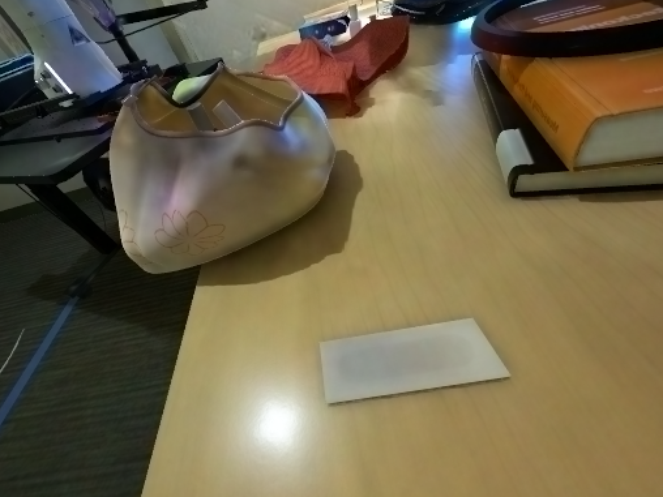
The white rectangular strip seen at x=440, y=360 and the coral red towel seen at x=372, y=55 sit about 510 millimetres from each other.
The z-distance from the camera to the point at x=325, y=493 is 138 millimetres.
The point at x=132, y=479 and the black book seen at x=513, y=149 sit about 1196 millimetres from each other.
